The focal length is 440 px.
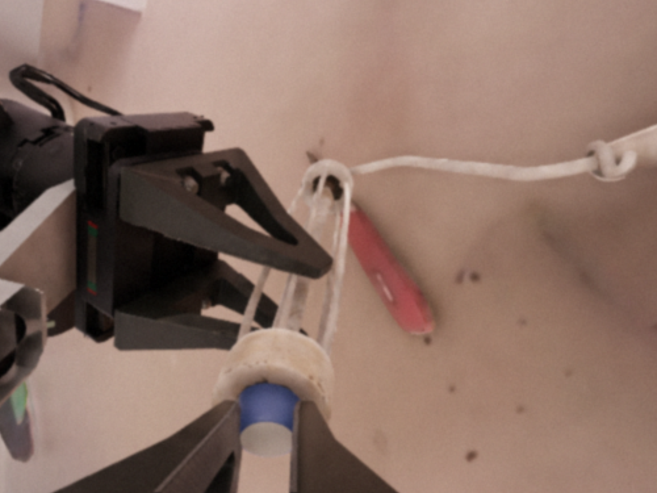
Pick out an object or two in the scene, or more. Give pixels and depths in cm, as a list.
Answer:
- red knife (360, 239): 40.4 cm

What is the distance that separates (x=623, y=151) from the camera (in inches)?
8.40

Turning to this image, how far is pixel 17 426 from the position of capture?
1.635 m

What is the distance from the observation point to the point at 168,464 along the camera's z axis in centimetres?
7.6

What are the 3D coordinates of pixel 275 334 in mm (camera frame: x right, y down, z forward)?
(-16, 27, 134)

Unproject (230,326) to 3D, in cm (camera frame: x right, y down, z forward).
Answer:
(-4.2, 3.4, 18.7)

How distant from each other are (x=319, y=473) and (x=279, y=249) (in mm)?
102

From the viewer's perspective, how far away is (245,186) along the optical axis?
199mm

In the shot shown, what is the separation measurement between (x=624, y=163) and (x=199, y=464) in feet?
0.713

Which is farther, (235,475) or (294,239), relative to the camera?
(294,239)

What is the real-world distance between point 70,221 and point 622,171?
0.241 metres

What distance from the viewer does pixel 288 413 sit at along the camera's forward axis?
0.122 metres

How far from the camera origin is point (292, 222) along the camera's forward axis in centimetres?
18.8

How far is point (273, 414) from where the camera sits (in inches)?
4.70

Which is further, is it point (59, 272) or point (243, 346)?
point (59, 272)

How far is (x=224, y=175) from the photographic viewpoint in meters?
0.191

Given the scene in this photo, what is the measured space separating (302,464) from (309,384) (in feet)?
0.157

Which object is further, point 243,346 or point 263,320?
point 263,320
